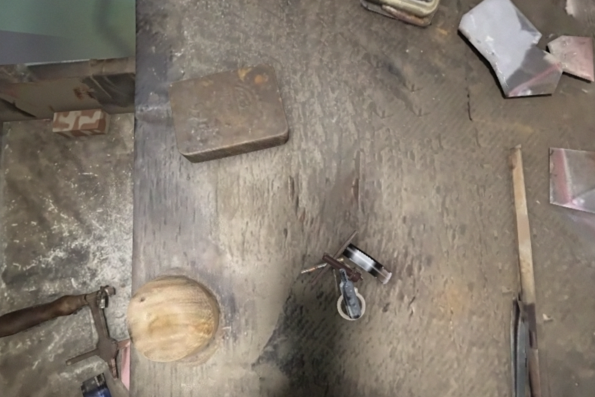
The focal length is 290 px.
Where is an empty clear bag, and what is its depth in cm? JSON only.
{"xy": [582, 190], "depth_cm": 23.4}
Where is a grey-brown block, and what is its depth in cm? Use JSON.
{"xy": [200, 132], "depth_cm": 22.1}
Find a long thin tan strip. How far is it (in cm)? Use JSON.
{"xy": [520, 209], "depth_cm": 23.0}
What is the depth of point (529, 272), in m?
0.22
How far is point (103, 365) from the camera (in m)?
0.32
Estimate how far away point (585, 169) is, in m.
0.24
